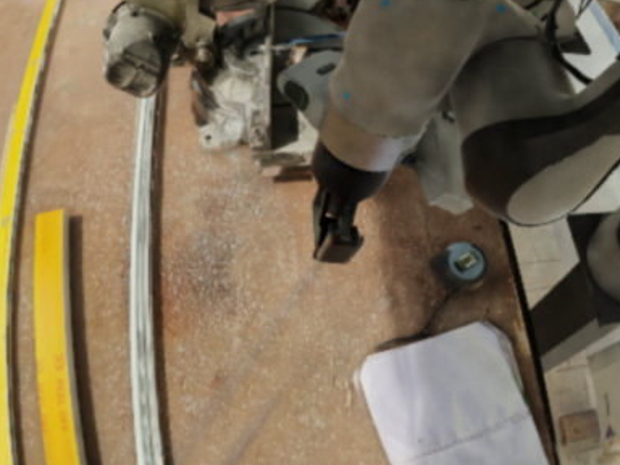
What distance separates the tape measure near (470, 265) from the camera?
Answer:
About 68.3 cm from the camera.
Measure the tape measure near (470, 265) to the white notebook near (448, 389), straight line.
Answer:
Roughly 17.7 cm in a straight line.
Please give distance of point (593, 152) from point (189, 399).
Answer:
About 56.0 cm, straight-line.
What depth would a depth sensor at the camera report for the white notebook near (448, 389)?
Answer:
The camera is 62.4 cm from the white notebook near (448, 389).
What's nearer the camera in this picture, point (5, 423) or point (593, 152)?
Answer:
It's point (593, 152).
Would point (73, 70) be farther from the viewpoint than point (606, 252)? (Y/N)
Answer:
Y.
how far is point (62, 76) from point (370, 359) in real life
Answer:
Around 81.8 cm.
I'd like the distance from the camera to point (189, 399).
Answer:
63.5 cm.
